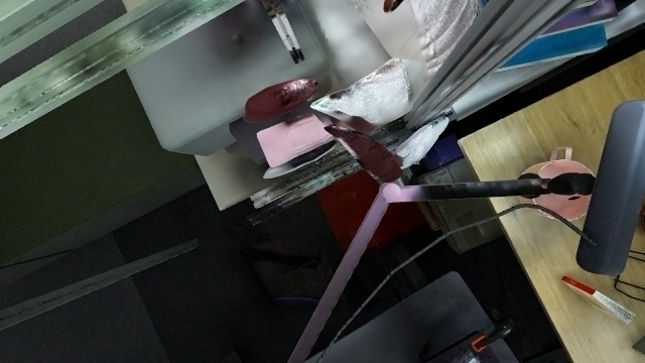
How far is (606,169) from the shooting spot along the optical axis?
316 millimetres

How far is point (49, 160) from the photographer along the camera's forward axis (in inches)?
48.99

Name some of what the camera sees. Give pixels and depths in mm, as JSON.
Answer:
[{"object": "red white book", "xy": [606, 301], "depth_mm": 629}]

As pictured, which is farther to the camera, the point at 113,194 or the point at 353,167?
the point at 353,167

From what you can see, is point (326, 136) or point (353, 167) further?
point (353, 167)

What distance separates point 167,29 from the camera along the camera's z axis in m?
0.387

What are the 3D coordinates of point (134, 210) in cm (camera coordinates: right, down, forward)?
(-85.5, 13.1, 144.7)

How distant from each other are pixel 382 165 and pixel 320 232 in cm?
84.3

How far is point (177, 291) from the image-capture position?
1.637 meters

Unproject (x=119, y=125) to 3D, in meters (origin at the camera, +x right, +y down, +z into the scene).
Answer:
(-0.773, -0.213, 1.210)

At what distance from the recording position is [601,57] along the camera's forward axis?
1406 mm

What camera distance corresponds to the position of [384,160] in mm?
762

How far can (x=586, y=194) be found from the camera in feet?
1.101

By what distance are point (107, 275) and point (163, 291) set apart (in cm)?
67.6

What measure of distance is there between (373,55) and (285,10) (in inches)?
9.42

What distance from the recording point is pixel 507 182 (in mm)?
414

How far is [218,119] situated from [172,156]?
0.488 m

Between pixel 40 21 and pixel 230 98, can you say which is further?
pixel 230 98
